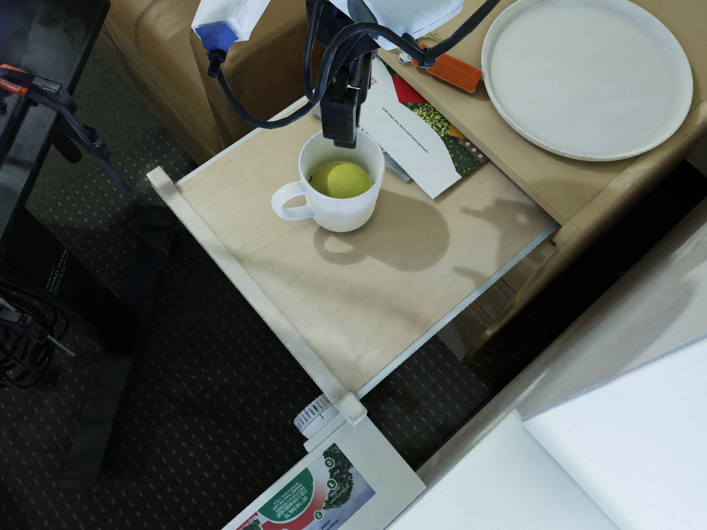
measured depth of pixel [433, 476] (millimetres) ... 777
estimated depth of the orange screwdriver seen at [455, 66] (millimetres) ... 743
the white plate seen at [601, 54] z-depth (millimetres) ... 783
